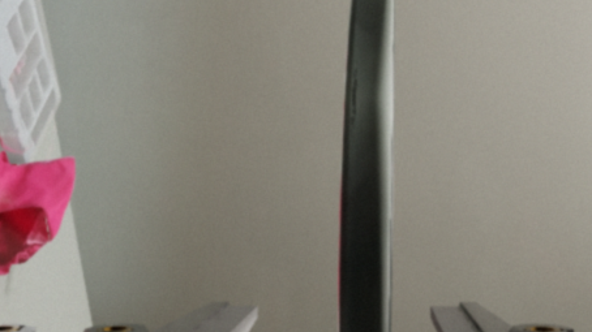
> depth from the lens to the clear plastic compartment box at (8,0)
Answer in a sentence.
From where the picture was taken, the clear plastic compartment box at (8,0) is about 22.8 inches away.
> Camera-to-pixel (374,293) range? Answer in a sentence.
In this image, the depth of pixel (374,293) is roughly 7.9 inches.
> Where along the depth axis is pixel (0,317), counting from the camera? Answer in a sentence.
The distance between the lens and pixel (0,317) is 25.2 inches.
